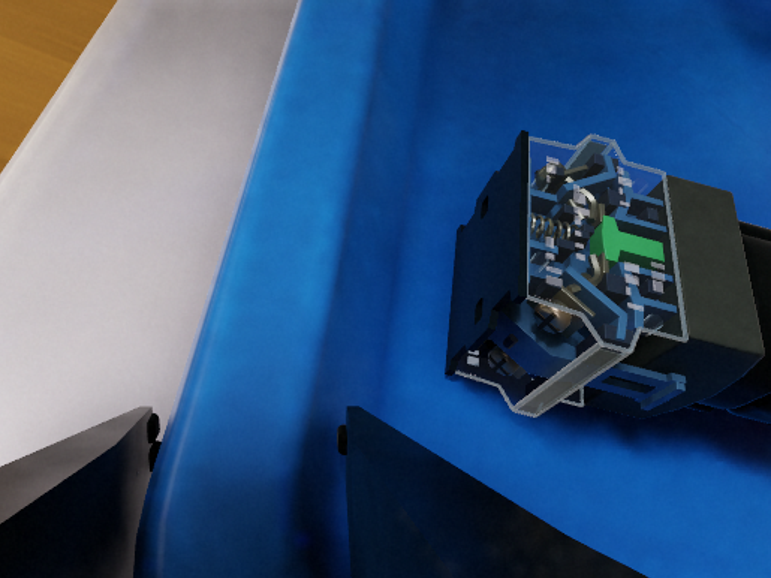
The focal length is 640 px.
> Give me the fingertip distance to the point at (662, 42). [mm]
about 163 mm
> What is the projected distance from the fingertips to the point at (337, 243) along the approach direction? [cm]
about 1.2 cm
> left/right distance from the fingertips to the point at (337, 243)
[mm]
right: 11 mm
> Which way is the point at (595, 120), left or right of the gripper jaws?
right
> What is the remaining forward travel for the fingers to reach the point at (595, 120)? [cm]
about 8.2 cm
